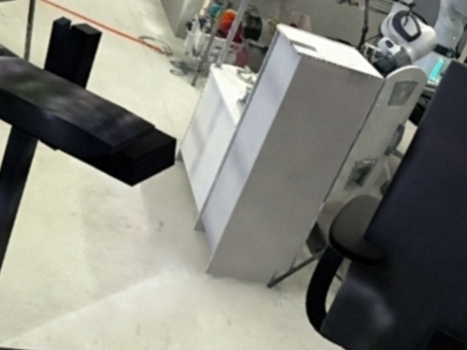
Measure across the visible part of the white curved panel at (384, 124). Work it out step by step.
Actual size ≈ 51.3 cm
Opposite edges: (348, 197), (414, 66)
Apparent size = √((414 − 348)² + (197 − 66)²) = 147 px
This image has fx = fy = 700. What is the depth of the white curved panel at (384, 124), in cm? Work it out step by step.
Depth = focal length × actual size ÷ apparent size = 700 × 51.3 ÷ 147 = 244.3 cm
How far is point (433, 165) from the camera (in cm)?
129.3
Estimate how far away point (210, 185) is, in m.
2.524
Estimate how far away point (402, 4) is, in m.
2.473
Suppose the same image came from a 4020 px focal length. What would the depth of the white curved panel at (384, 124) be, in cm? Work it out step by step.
Depth = focal length × actual size ÷ apparent size = 4020 × 51.3 ÷ 147 = 1402.9 cm
